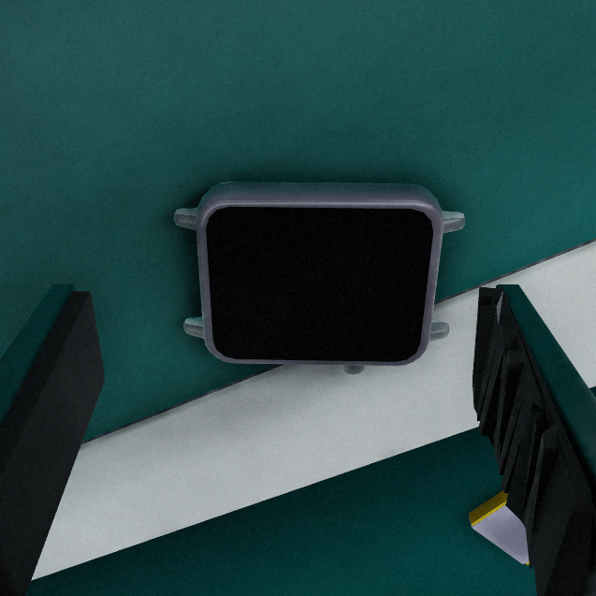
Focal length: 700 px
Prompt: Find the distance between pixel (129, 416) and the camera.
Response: 7 inches.

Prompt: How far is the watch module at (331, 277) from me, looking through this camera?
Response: 6 inches.

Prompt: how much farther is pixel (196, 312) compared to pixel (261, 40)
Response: 1 inch.

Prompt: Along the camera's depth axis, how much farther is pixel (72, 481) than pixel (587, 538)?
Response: 4 inches.

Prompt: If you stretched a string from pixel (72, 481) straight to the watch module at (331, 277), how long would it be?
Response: 4 inches.

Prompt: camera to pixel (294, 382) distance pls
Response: 6 inches.

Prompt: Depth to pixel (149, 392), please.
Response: 7 inches.

